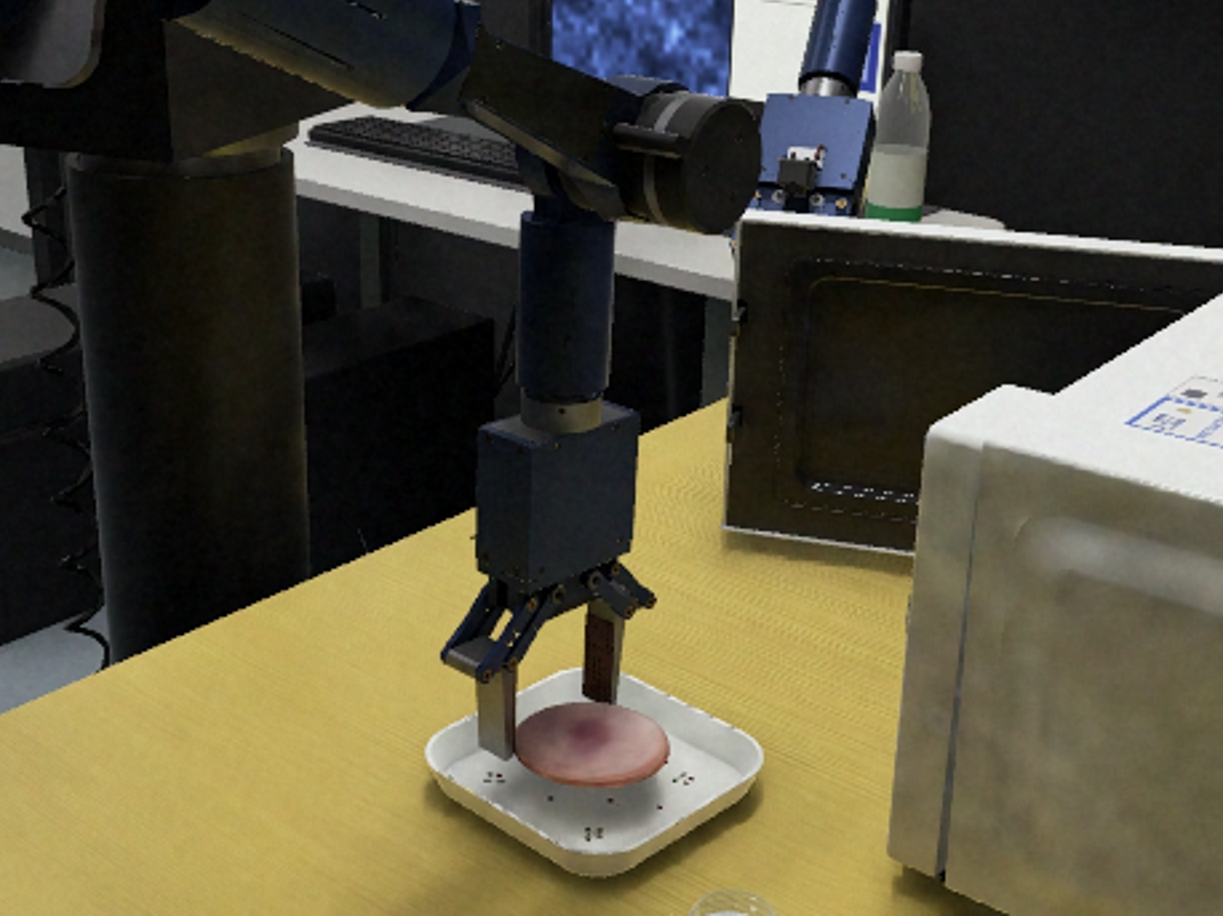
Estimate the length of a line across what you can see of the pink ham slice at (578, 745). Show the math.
Actual span ≈ 8.4 cm
Edge pixels: (515, 745), (669, 745)
Span in the image = 669 - 515 = 154 px
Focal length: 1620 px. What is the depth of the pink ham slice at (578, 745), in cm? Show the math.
Distance = focal length * actual span / span in the image = 1620 * 8.4 / 154 = 88.4 cm
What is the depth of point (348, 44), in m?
0.585
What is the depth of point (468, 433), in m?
2.564
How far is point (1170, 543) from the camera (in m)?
0.678
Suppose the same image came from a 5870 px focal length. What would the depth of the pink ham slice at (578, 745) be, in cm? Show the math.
Distance = focal length * actual span / span in the image = 5870 * 8.4 / 154 = 320.2 cm
